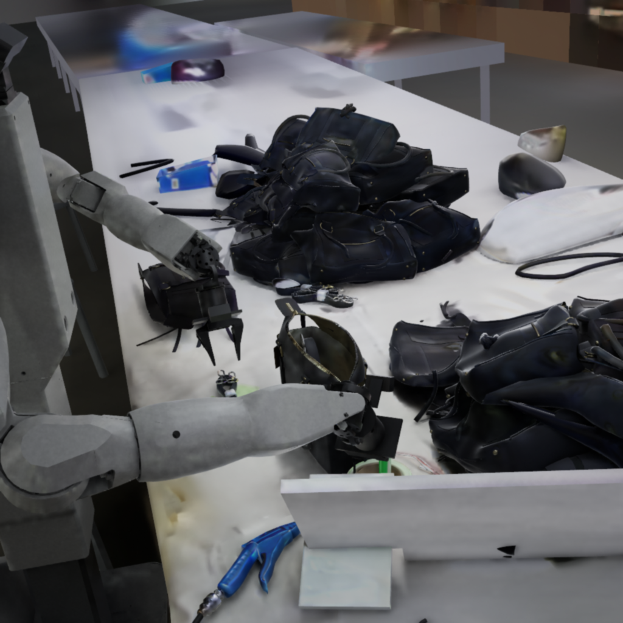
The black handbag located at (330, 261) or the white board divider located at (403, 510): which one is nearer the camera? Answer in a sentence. It's the white board divider.
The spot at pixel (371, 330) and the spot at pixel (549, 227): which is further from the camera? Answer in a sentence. The spot at pixel (549, 227) is more distant.
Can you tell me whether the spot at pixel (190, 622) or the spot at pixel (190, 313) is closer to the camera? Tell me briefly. Looks like the spot at pixel (190, 622).
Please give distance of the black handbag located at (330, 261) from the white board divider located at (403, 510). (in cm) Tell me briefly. Close to 122 cm.
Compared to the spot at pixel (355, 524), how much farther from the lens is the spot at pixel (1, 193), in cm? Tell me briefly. Just about 20 cm.
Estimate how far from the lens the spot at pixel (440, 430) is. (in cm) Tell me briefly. Somewhere near 152 cm.
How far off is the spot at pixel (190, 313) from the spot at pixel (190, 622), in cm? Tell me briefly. 102 cm
